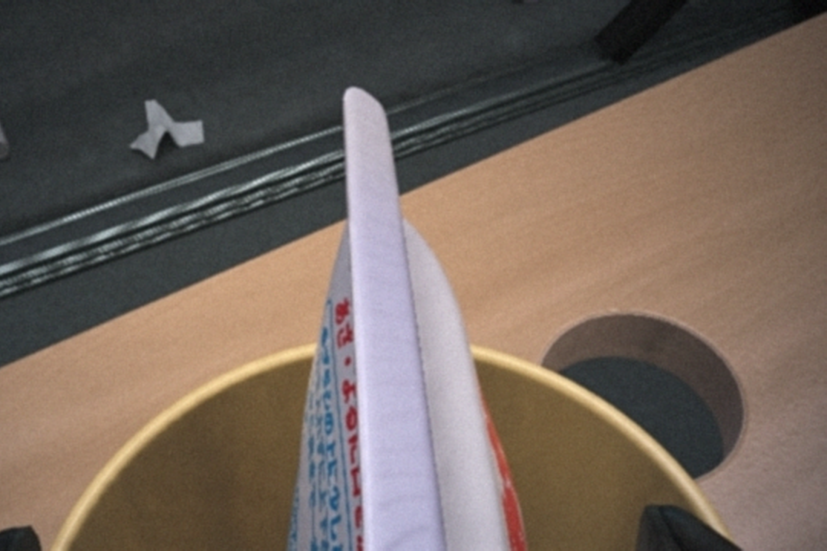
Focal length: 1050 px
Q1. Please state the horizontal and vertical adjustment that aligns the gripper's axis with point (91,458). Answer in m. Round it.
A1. left by 0.06 m, down by 0.09 m

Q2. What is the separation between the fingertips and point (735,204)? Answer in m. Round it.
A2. 0.23 m

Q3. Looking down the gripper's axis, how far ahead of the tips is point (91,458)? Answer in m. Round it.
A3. 0.13 m

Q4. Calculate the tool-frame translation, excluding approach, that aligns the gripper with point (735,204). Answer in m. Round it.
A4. right by 0.12 m, down by 0.05 m

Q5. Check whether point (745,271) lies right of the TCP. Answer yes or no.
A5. yes

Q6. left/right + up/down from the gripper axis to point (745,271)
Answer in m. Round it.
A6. right by 0.11 m, down by 0.06 m

